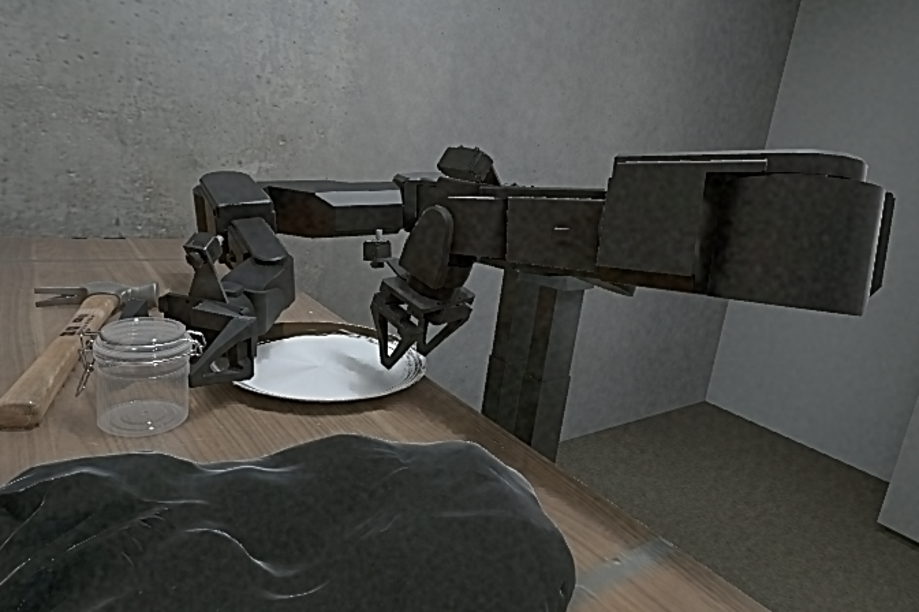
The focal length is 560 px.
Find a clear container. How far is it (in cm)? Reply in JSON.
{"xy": [148, 359], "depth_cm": 48.8}
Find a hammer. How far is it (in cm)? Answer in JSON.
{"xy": [32, 392], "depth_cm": 50.2}
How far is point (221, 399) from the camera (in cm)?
59.2
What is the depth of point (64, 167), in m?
1.195
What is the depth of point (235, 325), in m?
0.564
